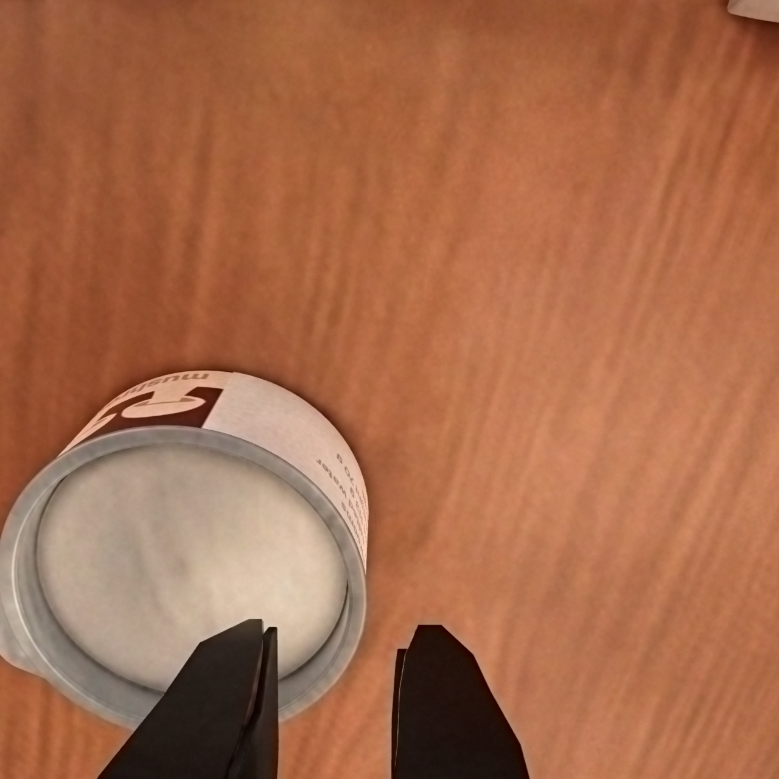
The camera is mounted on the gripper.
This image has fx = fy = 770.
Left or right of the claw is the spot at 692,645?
For the spot at 692,645, it's right.
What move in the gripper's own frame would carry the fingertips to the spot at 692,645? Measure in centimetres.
Shift 8.0 centimetres right, 3.5 centimetres down and 5.2 centimetres forward.
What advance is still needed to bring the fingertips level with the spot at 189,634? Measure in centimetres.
Estimated 2.7 centimetres.
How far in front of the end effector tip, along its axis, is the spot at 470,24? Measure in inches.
2.0 inches or so.
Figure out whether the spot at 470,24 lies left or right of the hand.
Right.
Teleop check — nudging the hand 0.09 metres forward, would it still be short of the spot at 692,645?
No
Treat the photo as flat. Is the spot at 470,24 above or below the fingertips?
In the photo, the spot at 470,24 is above the fingertips.
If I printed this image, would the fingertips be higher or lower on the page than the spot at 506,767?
In the image, the fingertips appear higher than the spot at 506,767.
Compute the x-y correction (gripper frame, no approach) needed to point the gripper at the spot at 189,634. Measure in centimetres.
Shift 3.1 centimetres left and 1.3 centimetres down.
